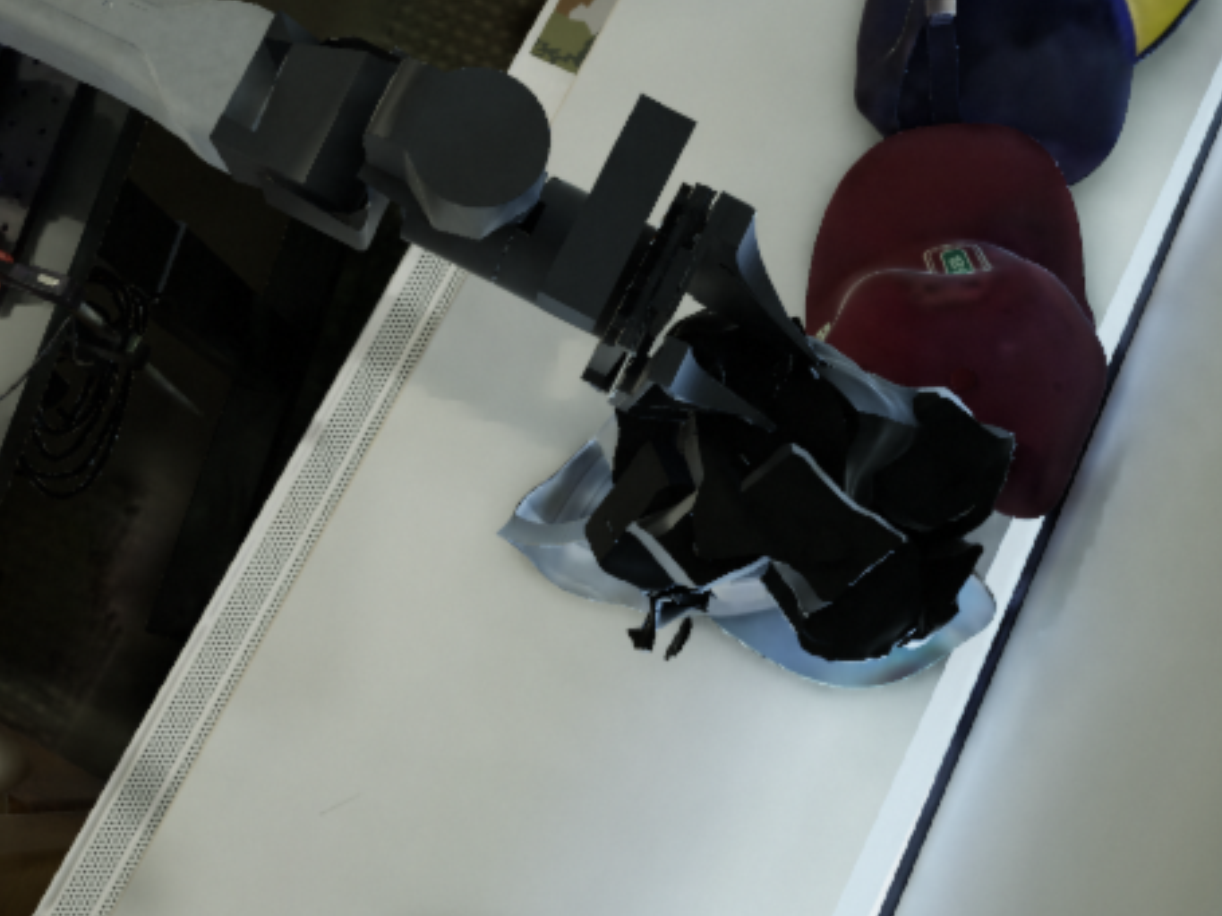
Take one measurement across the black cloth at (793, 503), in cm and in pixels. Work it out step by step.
Real size: about 19.5 cm
Opposite edges: (612, 457), (982, 552)
Apparent size = sqrt((982 - 612)^2 + (552 - 457)^2) = 382 px
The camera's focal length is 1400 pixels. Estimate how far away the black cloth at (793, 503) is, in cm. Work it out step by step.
Depth = focal length * real size / apparent size = 1400 * 19.5 / 382 = 71.5 cm
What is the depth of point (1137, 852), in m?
0.392
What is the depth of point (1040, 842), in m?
0.511
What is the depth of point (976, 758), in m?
0.734
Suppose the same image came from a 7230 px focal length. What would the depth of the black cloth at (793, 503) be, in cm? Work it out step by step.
Depth = focal length * real size / apparent size = 7230 * 19.5 / 382 = 369.1 cm
